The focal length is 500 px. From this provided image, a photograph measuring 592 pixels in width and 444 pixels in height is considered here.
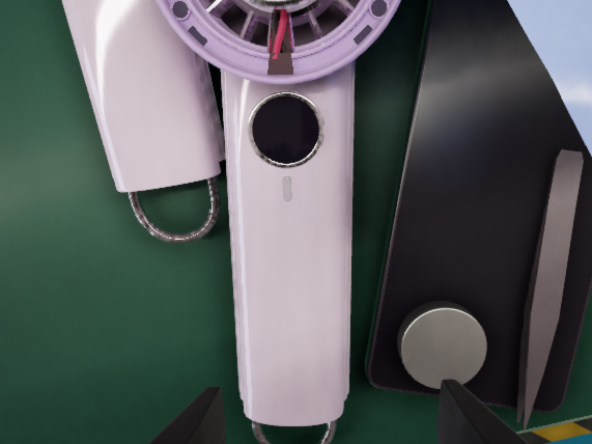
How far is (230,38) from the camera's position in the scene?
12.5 cm

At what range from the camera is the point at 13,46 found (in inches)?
7.18

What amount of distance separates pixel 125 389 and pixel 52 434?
0.04m

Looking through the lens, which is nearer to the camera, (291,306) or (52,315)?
(291,306)

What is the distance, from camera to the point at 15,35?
0.18 m

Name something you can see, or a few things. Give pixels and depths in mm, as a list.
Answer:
- slender grey strip (556, 219): 169 mm
- silver disc (434, 339): 172 mm

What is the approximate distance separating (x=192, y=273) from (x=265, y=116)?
0.08m

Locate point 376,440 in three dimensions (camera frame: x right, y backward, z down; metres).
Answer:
(0.032, -0.197, 0.087)

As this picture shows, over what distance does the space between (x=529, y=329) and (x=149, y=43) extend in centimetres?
15.6

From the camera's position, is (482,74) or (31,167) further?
(31,167)

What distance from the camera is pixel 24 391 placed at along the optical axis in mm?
201

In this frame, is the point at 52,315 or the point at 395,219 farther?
the point at 52,315

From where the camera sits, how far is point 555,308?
17.1 cm

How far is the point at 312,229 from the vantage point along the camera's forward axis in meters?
0.15

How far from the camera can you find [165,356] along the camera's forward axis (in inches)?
7.71

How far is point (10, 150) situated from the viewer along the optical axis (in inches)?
7.39

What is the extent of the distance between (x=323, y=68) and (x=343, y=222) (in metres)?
0.05

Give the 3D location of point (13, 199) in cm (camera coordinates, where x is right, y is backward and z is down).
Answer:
(-10.5, -19.0, -0.8)
